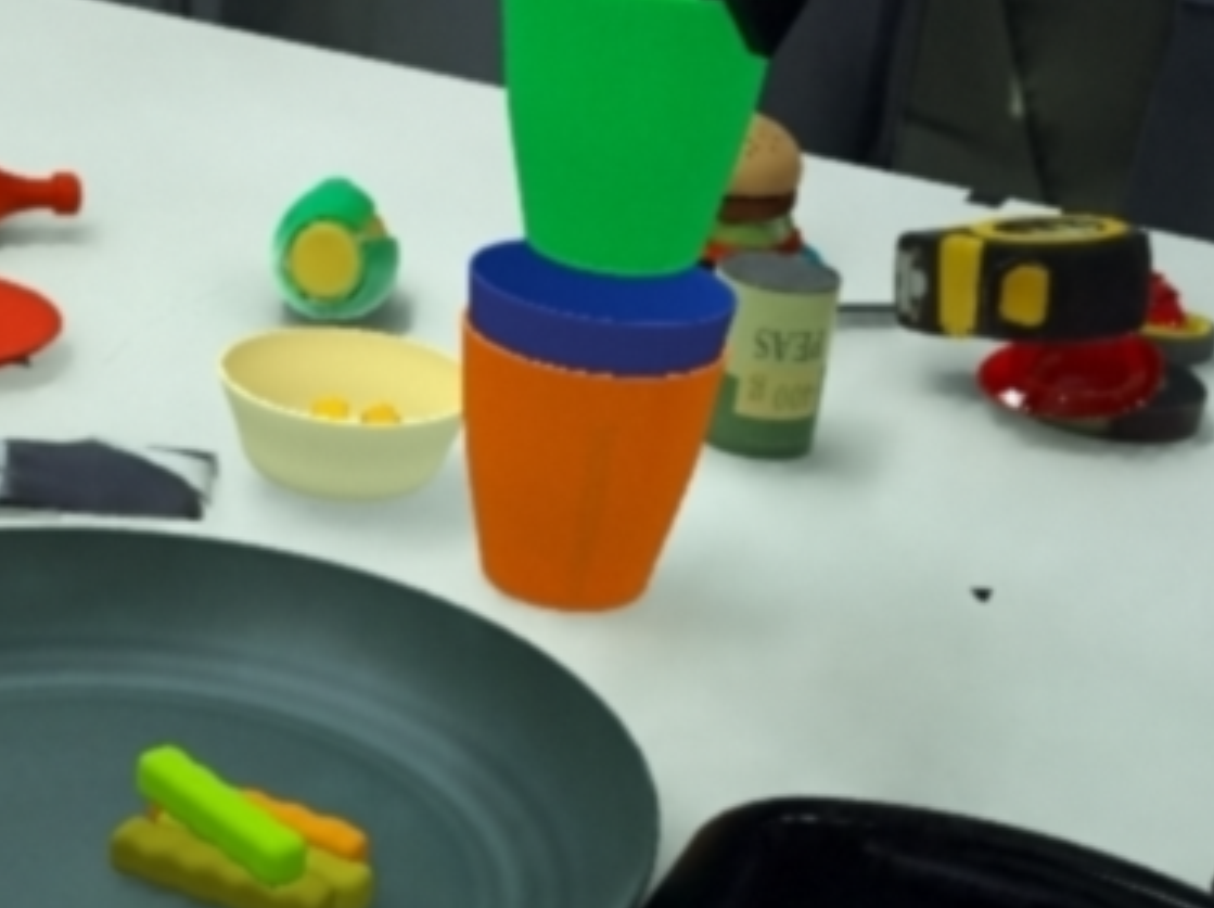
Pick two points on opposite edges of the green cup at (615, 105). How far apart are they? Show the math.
Real span ≈ 6.7 cm
Edges: (507, 105), (754, 105)
Apparent span = 754 - 507 = 247 px
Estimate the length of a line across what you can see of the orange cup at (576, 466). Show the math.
Real span ≈ 6.6 cm
Edges: (465, 450), (689, 483)
Apparent span = √((689 - 465)² + (483 - 450)²) = 226 px
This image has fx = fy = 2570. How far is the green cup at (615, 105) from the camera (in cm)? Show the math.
Distance = focal length × real span / apparent span = 2570 × 6.7 / 247 = 69.7 cm
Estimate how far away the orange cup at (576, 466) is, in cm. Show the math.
Distance = focal length × real span / apparent span = 2570 × 6.6 / 226 = 75.1 cm
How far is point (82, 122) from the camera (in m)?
1.146
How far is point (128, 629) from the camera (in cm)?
67.6
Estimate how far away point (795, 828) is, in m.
0.601
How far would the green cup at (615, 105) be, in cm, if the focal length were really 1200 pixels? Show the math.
Distance = focal length × real span / apparent span = 1200 × 6.7 / 247 = 32.6 cm
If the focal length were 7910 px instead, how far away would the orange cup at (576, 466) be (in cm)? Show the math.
Distance = focal length × real span / apparent span = 7910 × 6.6 / 226 = 231.0 cm
